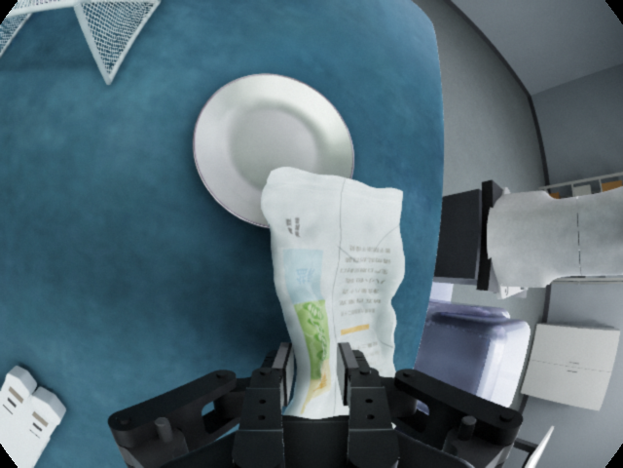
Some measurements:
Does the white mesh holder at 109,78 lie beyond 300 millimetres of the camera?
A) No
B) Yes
A
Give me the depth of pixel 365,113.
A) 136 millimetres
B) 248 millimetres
B
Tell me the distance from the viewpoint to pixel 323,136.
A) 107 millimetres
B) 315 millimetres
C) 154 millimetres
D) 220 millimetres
D
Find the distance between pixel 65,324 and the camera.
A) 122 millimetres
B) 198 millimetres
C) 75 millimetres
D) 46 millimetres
A
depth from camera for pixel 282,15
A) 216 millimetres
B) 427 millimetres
A
